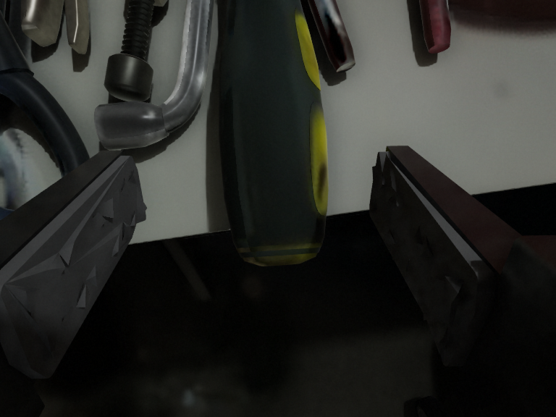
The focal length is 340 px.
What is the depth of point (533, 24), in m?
0.128
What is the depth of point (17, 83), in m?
0.106
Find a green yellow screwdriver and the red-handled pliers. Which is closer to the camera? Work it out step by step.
Green yellow screwdriver: at (261, 161), depth ≈ 8.9 cm
Red-handled pliers: at (326, 9), depth ≈ 11.7 cm
Depths: 8.9 < 11.7
Closer to the camera: green yellow screwdriver
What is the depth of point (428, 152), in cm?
12.5
